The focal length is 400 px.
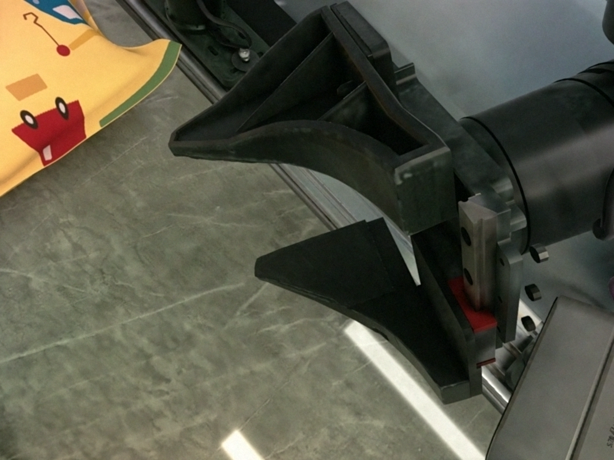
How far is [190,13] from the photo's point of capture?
0.431 m

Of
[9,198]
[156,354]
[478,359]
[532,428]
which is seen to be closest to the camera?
[532,428]

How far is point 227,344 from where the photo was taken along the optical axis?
375 millimetres

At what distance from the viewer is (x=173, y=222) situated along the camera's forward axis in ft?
1.332

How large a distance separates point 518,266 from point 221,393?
319 mm

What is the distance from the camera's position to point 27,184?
0.401 meters

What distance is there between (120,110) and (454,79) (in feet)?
1.278

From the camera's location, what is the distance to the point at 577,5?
22.28 inches

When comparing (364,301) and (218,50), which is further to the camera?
(218,50)

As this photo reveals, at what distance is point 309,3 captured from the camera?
513 millimetres

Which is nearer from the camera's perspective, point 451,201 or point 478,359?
point 451,201

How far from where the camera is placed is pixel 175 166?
1.395ft

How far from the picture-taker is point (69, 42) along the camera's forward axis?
0.335m

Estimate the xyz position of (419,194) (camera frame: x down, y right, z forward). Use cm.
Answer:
(-0.7, 2.4, 8.4)

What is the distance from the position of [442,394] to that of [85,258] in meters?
0.352

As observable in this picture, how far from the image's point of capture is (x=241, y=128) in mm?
149

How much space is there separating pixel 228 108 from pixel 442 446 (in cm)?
35.9

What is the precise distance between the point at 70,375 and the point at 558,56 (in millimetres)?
677

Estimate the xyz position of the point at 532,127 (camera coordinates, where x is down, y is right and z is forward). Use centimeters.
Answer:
(-3.3, 7.4, 13.1)

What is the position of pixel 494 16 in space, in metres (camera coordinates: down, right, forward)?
(-0.291, 0.255, 0.542)

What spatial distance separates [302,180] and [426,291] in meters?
0.273

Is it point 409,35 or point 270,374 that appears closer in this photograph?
point 270,374

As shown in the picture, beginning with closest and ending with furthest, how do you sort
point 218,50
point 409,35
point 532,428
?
1. point 532,428
2. point 218,50
3. point 409,35
